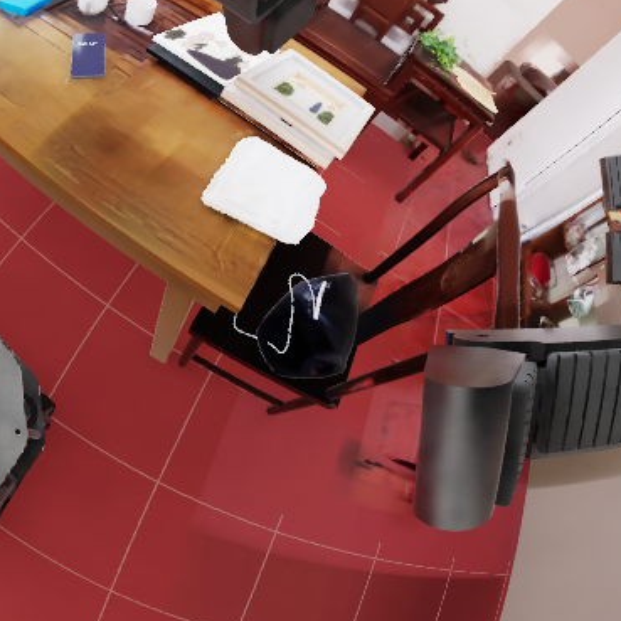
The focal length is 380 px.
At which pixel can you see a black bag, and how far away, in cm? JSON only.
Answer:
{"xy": [327, 330], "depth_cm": 80.0}

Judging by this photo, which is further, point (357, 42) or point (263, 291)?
point (357, 42)

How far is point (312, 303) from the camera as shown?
2.671 ft

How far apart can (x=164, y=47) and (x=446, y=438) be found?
2.826 ft

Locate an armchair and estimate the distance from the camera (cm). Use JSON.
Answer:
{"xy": [340, 47], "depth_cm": 139.3}

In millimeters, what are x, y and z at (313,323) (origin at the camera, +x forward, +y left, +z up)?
(783, -7, -27)

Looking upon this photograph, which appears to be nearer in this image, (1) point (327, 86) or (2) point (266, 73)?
(2) point (266, 73)

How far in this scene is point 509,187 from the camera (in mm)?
605

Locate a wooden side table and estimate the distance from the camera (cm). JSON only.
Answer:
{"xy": [433, 113], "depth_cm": 170.1}

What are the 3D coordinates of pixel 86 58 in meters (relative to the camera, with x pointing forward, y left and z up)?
(0.544, 0.455, 0.461)

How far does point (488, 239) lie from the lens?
0.623m

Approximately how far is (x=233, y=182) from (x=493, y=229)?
0.466 m

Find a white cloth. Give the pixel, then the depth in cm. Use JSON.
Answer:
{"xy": [265, 204], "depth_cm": 62.4}

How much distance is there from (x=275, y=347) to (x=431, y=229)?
438 mm

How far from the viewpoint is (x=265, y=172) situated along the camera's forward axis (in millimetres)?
644

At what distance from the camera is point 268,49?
86mm

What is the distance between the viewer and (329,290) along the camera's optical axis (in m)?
0.881

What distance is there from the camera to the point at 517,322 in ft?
1.506

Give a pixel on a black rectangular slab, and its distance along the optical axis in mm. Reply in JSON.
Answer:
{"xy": [191, 74], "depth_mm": 631}

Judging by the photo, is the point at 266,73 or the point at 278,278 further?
the point at 278,278

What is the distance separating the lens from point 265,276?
941mm

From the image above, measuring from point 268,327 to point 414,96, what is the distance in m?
1.577
